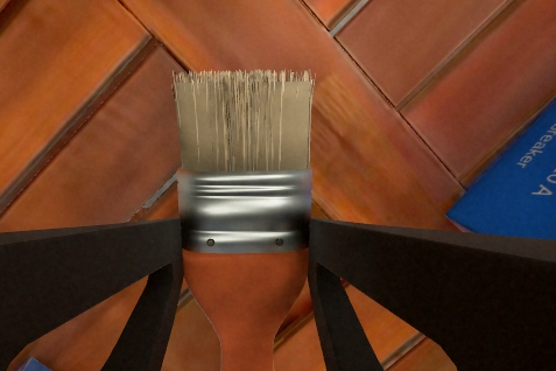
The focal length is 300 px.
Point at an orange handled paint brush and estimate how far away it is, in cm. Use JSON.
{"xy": [223, 177], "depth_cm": 7.4}
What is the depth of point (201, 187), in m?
0.07
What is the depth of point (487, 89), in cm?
12.0
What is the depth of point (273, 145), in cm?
7.4
